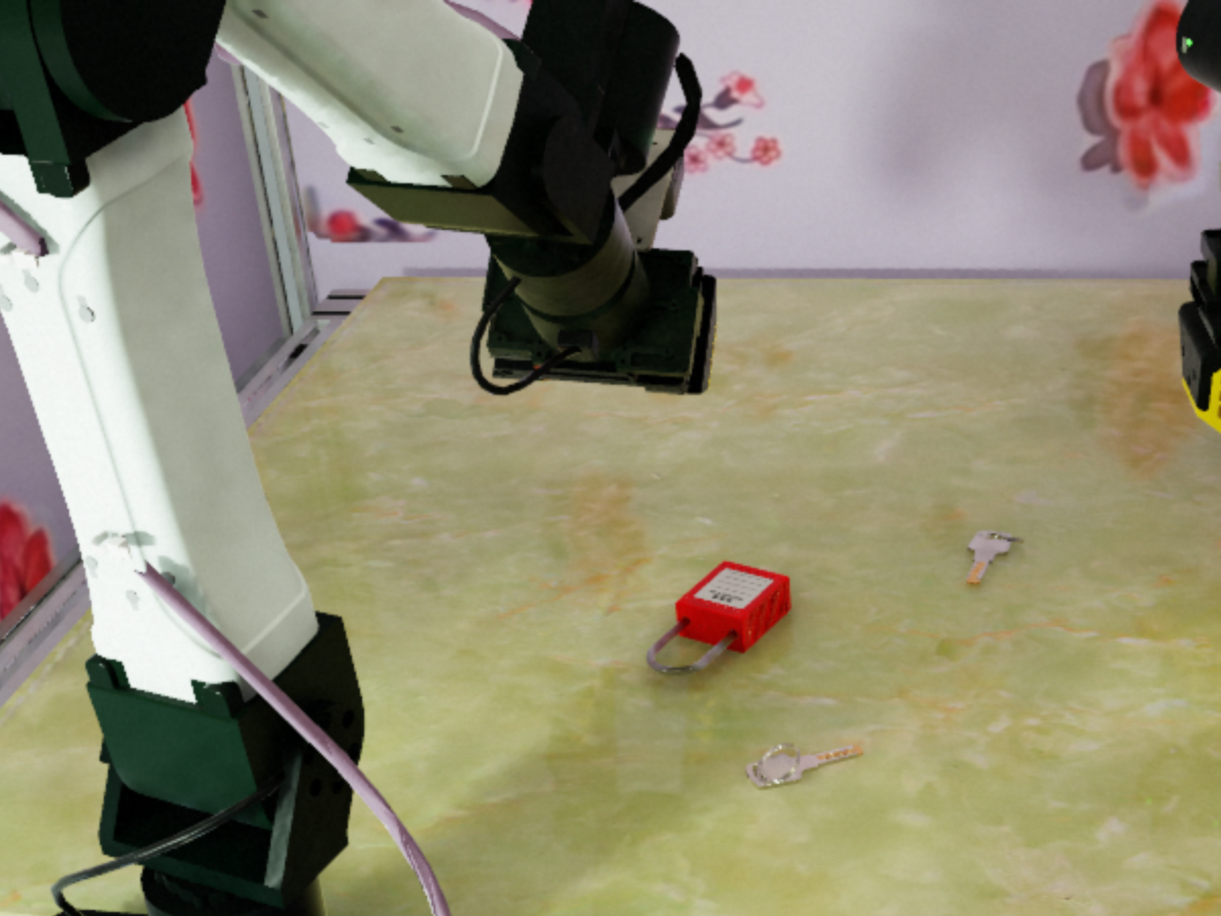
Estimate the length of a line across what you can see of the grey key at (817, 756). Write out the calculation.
True size: about 5.1 cm
Opposite edges: (747, 774), (858, 746)
Size in the image = sqrt((858 - 747)^2 + (774 - 746)^2) = 114 px
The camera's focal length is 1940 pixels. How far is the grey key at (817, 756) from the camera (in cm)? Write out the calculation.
Distance from the camera = focal length * true size / size in the image = 1940 * 5.1 / 114 = 86.8 cm
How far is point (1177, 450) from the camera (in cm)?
105.9
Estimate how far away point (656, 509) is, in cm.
106.3
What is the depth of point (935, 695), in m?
0.882
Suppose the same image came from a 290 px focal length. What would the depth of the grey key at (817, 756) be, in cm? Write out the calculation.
Distance from the camera = focal length * true size / size in the image = 290 * 5.1 / 114 = 13.0 cm
